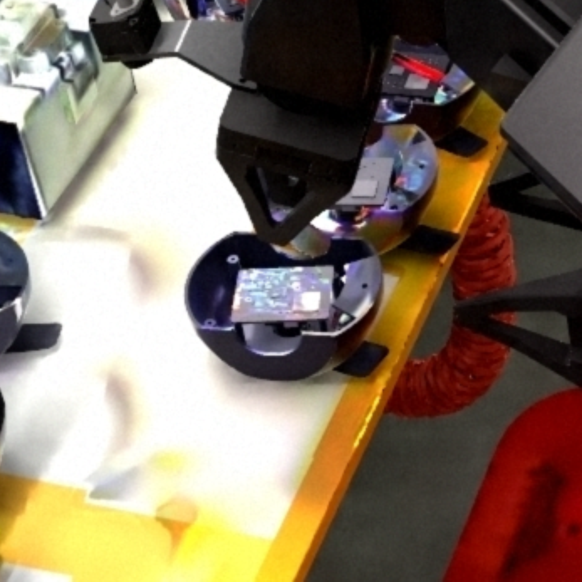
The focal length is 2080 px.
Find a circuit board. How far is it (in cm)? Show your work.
Location: (282, 307)
Endpoints: (282, 268), (282, 336)
Apparent size = 336 - 268 = 68 px
Physical size: about 3.6 cm
Distance from the camera = focal length * physical size / apparent size = 2080 * 3.6 / 68 = 110.1 cm
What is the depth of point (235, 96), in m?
0.965
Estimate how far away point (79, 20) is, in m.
1.212
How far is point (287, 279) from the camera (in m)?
1.092
